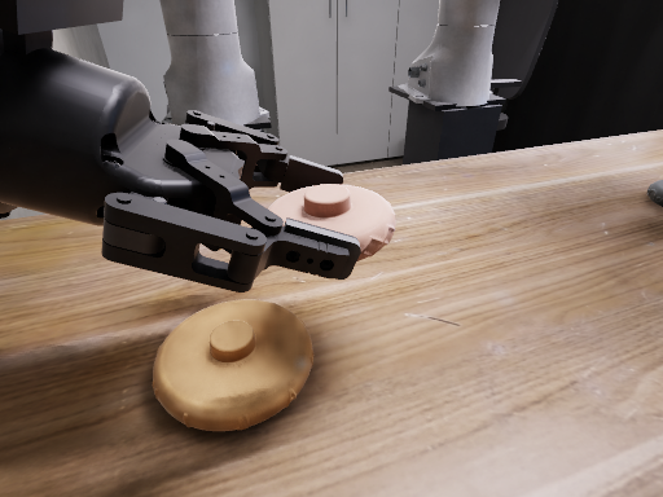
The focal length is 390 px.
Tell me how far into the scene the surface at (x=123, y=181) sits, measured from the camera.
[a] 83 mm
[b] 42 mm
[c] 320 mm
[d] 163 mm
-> d
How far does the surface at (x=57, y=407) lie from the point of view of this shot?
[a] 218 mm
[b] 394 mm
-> a
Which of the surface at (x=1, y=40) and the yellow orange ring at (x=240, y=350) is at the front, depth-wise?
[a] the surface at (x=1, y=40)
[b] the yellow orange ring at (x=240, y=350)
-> a
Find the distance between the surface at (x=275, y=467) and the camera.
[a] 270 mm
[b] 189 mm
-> b
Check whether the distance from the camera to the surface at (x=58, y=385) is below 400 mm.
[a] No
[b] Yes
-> b
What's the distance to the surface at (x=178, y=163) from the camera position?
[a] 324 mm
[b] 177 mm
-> b
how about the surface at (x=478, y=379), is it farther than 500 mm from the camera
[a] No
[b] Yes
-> a
